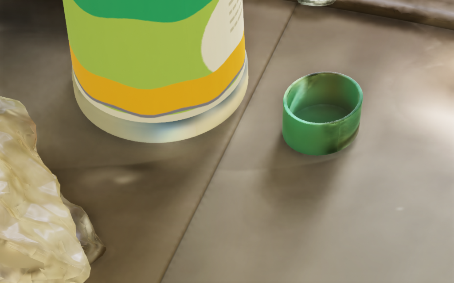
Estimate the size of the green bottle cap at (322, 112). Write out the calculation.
Physical span ≈ 4.7 cm
Opposite edges: (321, 155), (323, 71)
Apparent span = √((323 - 321)² + (155 - 71)²) = 84 px
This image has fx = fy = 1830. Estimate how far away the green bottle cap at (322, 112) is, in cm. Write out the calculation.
Distance = focal length × physical span / apparent span = 1830 × 4.7 / 84 = 102.4 cm
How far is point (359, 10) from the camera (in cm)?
106.7
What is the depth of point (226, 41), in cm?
96.5
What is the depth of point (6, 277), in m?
0.841
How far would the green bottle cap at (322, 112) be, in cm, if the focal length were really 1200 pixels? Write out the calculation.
Distance = focal length × physical span / apparent span = 1200 × 4.7 / 84 = 67.1 cm
